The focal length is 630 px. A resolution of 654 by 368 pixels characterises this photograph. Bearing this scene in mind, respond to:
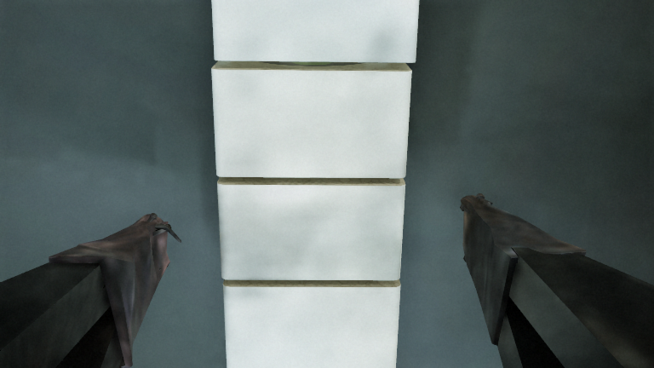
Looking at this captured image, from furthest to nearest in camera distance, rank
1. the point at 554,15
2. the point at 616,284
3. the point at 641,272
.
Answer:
the point at 641,272, the point at 554,15, the point at 616,284

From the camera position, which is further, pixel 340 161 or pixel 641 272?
pixel 641 272

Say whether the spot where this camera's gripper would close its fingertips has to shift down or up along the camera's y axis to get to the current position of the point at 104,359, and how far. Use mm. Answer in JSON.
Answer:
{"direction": "down", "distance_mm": 24}

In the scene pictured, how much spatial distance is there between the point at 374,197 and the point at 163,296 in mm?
80

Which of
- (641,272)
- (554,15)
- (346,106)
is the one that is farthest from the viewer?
(641,272)

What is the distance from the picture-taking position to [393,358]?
5.55 inches

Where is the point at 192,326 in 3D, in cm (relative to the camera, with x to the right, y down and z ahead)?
(-3.9, 4.1, 18.1)

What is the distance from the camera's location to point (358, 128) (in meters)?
0.12

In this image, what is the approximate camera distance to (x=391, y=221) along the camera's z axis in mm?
130

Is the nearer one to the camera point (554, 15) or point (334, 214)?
point (334, 214)

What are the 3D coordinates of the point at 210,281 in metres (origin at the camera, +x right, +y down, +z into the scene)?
(-0.032, 0.027, 0.176)

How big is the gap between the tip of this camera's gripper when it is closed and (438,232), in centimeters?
4.5

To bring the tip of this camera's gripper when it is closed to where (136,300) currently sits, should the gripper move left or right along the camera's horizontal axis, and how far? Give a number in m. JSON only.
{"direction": "left", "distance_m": 0.036}

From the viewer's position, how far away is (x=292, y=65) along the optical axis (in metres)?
0.12

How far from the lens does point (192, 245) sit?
17.2cm

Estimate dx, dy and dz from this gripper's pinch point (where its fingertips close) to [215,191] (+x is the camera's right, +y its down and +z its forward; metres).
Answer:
(-0.027, -0.006, 0.026)

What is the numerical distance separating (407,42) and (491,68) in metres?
0.05

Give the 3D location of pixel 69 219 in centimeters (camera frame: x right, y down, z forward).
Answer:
(-6.9, 0.9, 16.9)

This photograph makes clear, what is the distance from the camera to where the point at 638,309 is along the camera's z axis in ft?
0.29

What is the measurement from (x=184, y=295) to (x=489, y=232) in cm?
9.3

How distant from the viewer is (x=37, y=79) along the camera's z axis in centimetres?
15.6

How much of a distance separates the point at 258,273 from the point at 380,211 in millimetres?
29

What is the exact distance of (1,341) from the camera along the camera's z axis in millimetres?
82

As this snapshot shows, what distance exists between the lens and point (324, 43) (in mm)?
117

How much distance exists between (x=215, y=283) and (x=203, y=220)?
0.75 inches

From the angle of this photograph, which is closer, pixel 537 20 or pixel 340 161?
pixel 340 161
